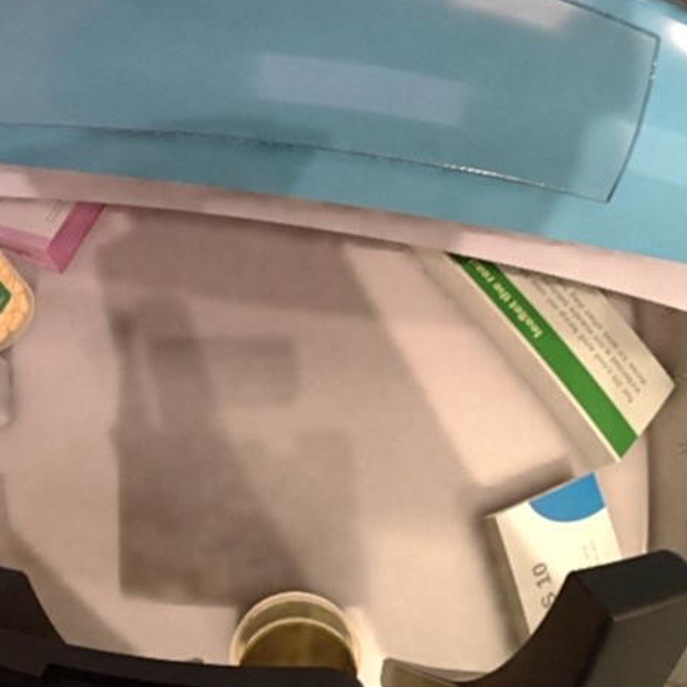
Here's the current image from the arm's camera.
[request] offset fingertips→the spot at (109, 190), gripper frame, all three axes
A. right: 5cm, up: 15cm and forward: 1cm
B. left: 5cm, down: 15cm and forward: 1cm
C. left: 5cm, up: 15cm and forward: 1cm
D. right: 5cm, down: 15cm and forward: 1cm
[reply] C
